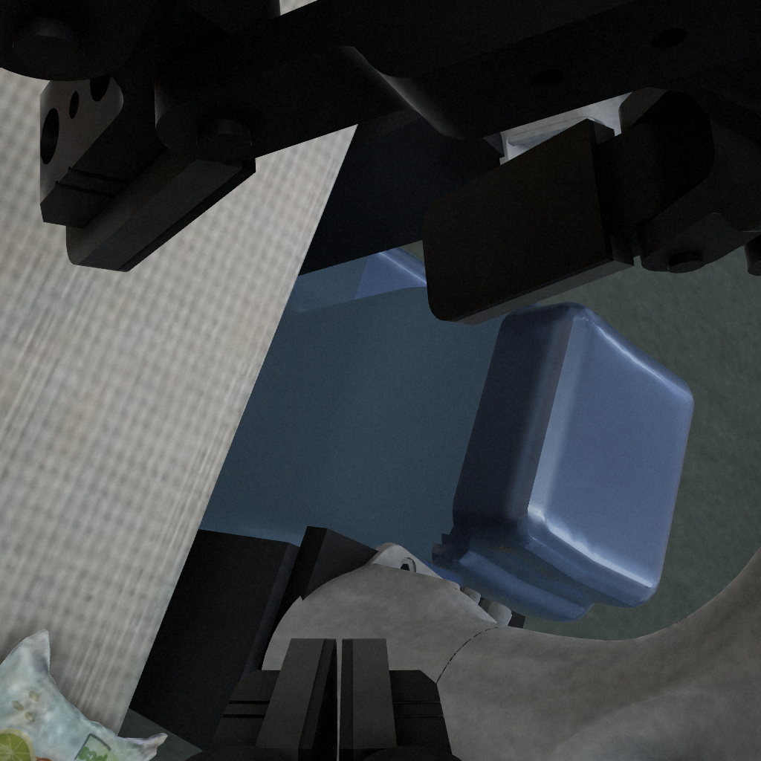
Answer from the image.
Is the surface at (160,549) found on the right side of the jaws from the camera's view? Nope
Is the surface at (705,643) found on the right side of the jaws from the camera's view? Yep
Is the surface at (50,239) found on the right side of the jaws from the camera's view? Nope
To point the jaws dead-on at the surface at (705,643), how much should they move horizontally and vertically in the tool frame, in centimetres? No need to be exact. Go 14 cm to the right and 8 cm down.
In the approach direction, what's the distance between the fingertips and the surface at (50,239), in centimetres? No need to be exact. It's 40 cm.
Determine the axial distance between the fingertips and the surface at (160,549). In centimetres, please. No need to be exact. Close to 41 cm.
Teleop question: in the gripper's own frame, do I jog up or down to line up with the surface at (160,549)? It's down.
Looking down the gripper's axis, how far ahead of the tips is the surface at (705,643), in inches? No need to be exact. That'd be 9 in.
